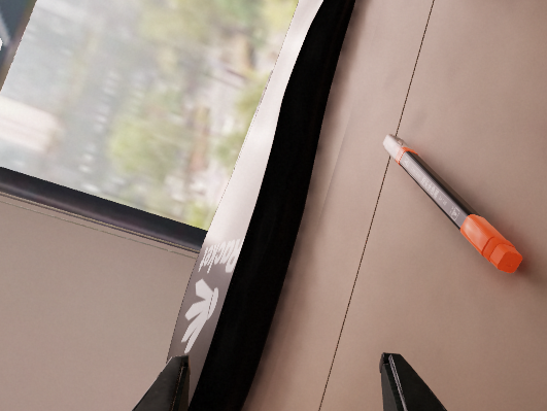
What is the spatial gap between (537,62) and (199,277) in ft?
1.295

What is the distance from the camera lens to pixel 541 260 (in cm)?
21.6

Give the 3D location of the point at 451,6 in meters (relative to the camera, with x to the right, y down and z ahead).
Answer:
(0.114, -0.127, 0.359)

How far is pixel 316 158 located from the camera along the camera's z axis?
0.501m

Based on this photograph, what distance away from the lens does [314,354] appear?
1.215 feet

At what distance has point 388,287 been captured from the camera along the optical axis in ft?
1.026

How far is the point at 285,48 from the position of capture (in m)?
0.610

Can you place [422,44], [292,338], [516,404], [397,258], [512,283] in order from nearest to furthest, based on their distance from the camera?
[516,404] → [512,283] → [397,258] → [422,44] → [292,338]

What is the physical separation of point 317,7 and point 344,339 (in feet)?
1.123

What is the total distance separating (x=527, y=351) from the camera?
20.7 centimetres

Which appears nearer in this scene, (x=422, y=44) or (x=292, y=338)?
(x=422, y=44)

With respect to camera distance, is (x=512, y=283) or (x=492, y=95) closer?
(x=512, y=283)

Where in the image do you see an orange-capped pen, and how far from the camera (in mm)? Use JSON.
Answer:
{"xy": [474, 229], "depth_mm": 239}

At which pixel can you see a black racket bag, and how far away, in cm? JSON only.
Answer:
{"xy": [241, 235], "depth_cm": 46.9}

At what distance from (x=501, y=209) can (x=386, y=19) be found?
260mm

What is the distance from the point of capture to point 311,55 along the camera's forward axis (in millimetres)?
525

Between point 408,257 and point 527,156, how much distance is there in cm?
8.7

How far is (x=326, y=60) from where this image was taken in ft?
1.722

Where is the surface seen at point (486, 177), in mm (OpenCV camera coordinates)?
(101, -13, 265)
